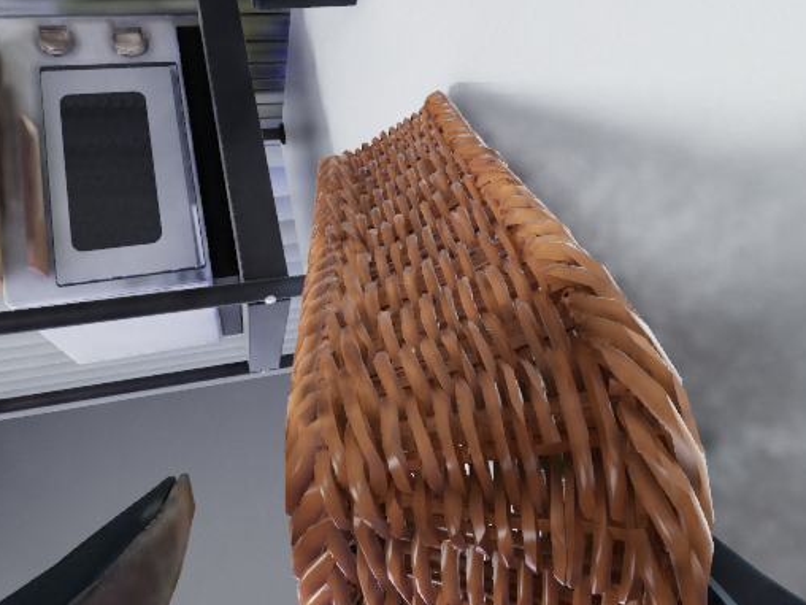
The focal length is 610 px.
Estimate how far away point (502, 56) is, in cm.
25.9
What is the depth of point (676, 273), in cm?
17.7
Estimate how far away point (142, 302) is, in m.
0.519
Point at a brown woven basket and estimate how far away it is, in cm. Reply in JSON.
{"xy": [378, 561], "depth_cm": 11.8}
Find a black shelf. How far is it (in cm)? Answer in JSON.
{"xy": [222, 53], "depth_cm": 62.4}
